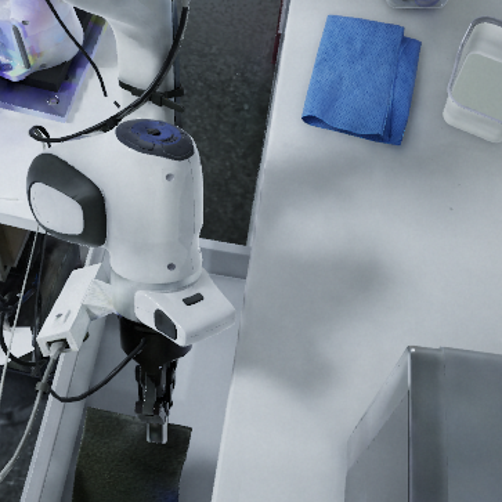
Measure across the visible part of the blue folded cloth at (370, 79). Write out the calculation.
True size ~ 13.5 cm
Edges: (314, 65), (413, 90)
Size in pixels = sqrt((413 - 314)**2 + (90 - 65)**2) = 102 px
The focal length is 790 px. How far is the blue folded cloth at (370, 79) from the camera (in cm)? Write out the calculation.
Depth = focal length * true size / size in pixels = 790 * 13.5 / 102 = 104.6 cm
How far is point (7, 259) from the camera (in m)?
1.34
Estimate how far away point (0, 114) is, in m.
1.15
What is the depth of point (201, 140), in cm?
211.0
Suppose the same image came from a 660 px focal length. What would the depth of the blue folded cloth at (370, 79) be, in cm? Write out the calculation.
Depth = focal length * true size / size in pixels = 660 * 13.5 / 102 = 87.4 cm
